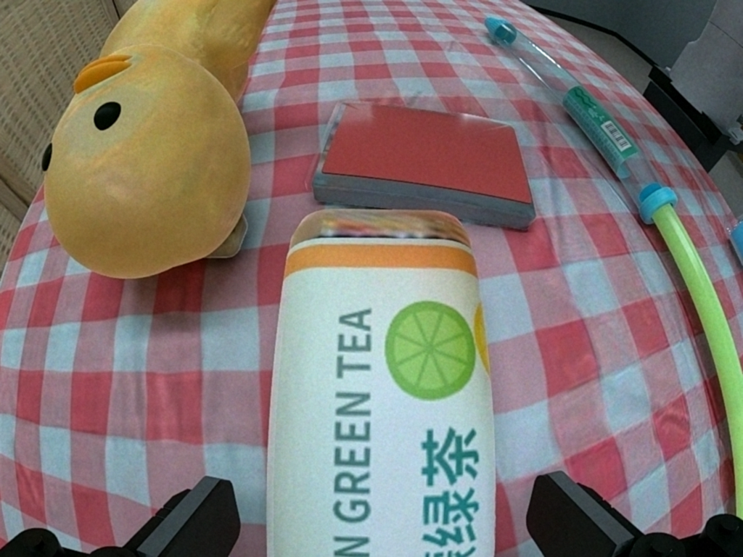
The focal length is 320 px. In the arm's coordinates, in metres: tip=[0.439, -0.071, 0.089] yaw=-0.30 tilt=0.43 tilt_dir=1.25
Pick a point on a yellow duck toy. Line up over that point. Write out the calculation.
Yellow duck toy: at (186, 180)
Where the gripper would land: (380, 486)
Gap right in the picture ≈ -0.063 m
Gap up in the picture ≈ 0.091 m
Picture right, in the arm's axes = (cos(yaw), sin(yaw)) = (cos(-0.30), sin(-0.30)) = (0.955, -0.296)
Picture up, in the arm's axes = (-sin(yaw), cos(yaw)) = (0.296, 0.955)
Move = gap right × picture right + gap up × picture up = -0.063 × (0.955, -0.296) + 0.091 × (0.296, 0.955) = (-0.033, 0.106) m
Goal = tip + move = (0.439, -0.071) + (-0.033, 0.106) = (0.406, 0.035) m
Distance to move = √((-0.033)² + 0.106²) = 0.111 m
Lined up before moving (within 0.02 m)? 0.111 ≥ 0.02, so no
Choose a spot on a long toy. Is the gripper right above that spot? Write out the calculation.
Long toy: at (618, 145)
Where the gripper would land: (380, 486)
Gap right in the picture ≈ 0.174 m
Gap up in the picture ≈ 0.186 m
Picture right, in the arm's axes = (cos(yaw), sin(yaw)) = (cos(-0.30), sin(-0.30)) = (0.955, -0.296)
Picture up, in the arm's axes = (-sin(yaw), cos(yaw)) = (0.296, 0.955)
Move = gap right × picture right + gap up × picture up = 0.174 × (0.955, -0.296) + 0.186 × (0.296, 0.955) = (0.221, 0.126) m
Goal = tip + move = (0.439, -0.071) + (0.221, 0.126) = (0.660, 0.055) m
Distance to move = √(0.221² + 0.126²) = 0.254 m
Lined up (within 0.02 m)? 0.254 ≥ 0.02, so no
